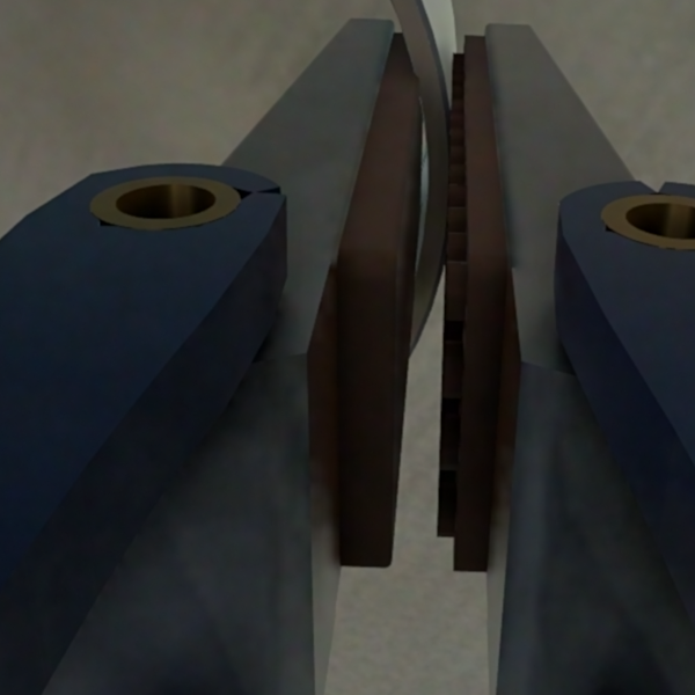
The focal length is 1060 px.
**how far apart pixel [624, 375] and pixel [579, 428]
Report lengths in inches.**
0.4 inches

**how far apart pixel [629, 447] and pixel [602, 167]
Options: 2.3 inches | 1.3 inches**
1.3 inches

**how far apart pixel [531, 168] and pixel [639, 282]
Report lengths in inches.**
1.0 inches

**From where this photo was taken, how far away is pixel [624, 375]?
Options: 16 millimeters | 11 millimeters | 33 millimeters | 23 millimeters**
33 millimeters

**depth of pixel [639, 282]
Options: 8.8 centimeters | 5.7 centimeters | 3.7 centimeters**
3.7 centimeters

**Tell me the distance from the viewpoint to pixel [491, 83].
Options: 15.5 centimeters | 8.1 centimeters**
8.1 centimeters

